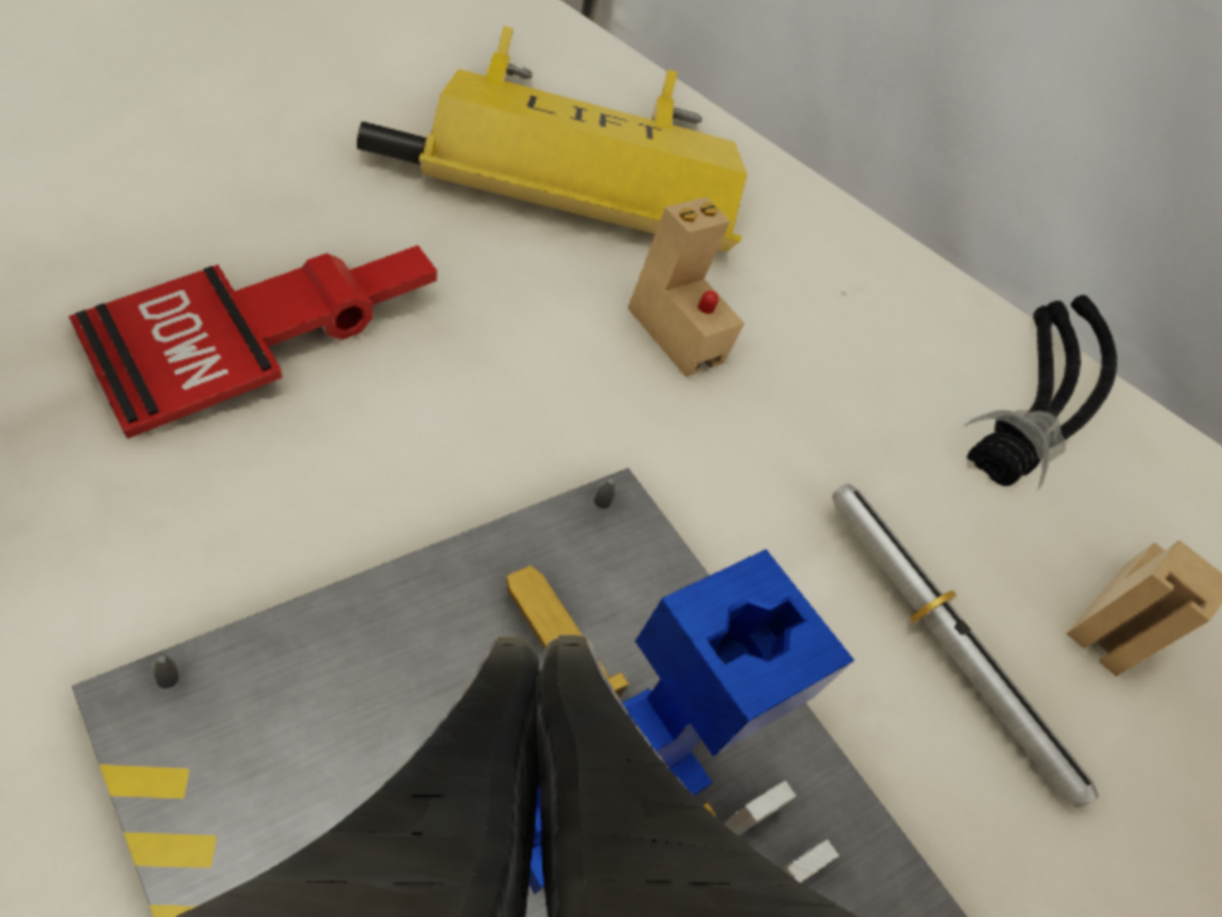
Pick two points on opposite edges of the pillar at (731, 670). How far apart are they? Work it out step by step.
Real size ≈ 4.0 cm
Endpoints: (683, 587), (764, 726)
Apparent size = √((764 − 683)² + (726 − 587)²) = 161 px
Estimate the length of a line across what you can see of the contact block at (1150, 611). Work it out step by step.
Real size ≈ 5.6 cm
Endpoints: (1104, 666), (1199, 554)
Apparent size = √((1199 − 1104)² + (666 − 554)²) = 147 px
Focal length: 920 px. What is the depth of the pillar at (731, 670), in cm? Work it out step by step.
Distance from the camera = focal length × real size ÷ apparent size = 920 × 4.0 ÷ 161 = 22.9 cm
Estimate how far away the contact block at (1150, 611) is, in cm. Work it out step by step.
Distance from the camera = focal length × real size ÷ apparent size = 920 × 5.6 ÷ 147 = 35.0 cm
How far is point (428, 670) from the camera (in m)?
0.31
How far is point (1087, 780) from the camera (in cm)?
32.8
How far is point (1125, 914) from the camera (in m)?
0.31
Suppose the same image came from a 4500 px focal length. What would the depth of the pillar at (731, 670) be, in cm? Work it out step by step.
Distance from the camera = focal length × real size ÷ apparent size = 4500 × 4.0 ÷ 161 = 111.8 cm
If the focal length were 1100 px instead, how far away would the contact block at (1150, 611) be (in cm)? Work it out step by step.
Distance from the camera = focal length × real size ÷ apparent size = 1100 × 5.6 ÷ 147 = 41.9 cm
